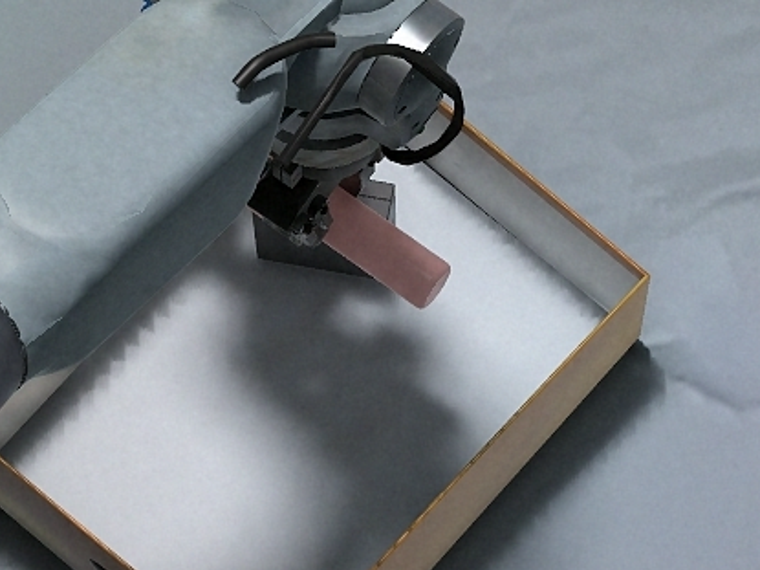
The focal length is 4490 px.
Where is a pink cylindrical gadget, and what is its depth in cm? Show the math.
Position in the image: (394, 270)
Edges: (365, 271), (396, 227)
Size in pixels = sqrt((396 - 365)**2 + (271 - 227)**2) = 54 px
Real size ~ 2.6 cm
Distance from the camera = focal length * real size / size in pixels = 4490 * 2.6 / 54 = 216.2 cm
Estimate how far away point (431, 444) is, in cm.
235.3
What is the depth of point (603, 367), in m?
2.347
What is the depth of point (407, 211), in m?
2.387
